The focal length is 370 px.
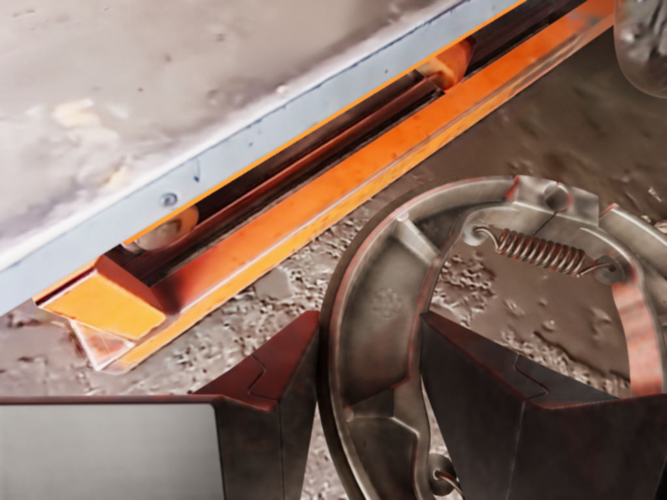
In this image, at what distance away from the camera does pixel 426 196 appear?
11.2cm

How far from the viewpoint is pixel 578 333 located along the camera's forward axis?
0.345m

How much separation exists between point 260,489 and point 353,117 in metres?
0.443

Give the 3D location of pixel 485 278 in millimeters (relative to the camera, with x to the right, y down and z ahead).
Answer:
(150, 29, 366)

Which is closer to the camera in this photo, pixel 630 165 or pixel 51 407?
pixel 51 407

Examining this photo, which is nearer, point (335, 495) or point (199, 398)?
point (199, 398)

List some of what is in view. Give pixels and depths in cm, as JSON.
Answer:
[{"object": "metal brake shoe assembly", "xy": [407, 263], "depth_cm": 11.3}]

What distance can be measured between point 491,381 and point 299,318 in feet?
0.161

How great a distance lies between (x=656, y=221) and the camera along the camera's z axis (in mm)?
396

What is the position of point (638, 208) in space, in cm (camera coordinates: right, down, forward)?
(32.9, -4.5, 40.2)

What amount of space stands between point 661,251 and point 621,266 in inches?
0.41

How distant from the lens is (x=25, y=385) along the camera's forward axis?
0.318 meters

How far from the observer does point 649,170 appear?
0.423 metres

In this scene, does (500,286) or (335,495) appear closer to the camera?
(335,495)

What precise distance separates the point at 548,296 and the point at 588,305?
0.037 metres

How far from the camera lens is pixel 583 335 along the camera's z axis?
1.130ft

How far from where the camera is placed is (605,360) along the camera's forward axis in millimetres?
335

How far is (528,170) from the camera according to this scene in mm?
421
